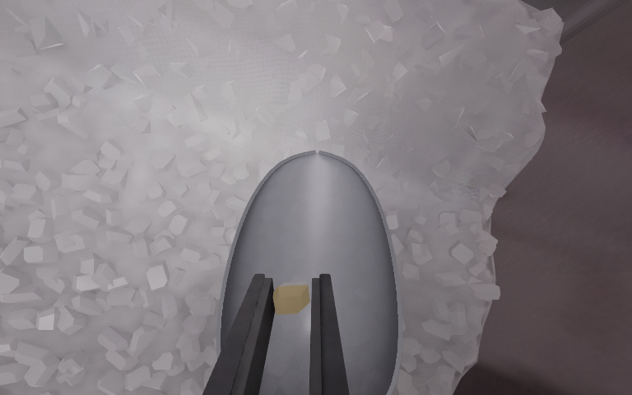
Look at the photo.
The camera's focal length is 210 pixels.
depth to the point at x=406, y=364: 12.5 centimetres
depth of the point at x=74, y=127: 10.8 centimetres
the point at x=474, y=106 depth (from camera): 12.2 centimetres
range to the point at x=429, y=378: 12.9 centimetres
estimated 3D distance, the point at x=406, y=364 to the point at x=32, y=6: 27.3 centimetres
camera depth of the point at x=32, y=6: 10.1 centimetres
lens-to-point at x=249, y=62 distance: 11.5 centimetres
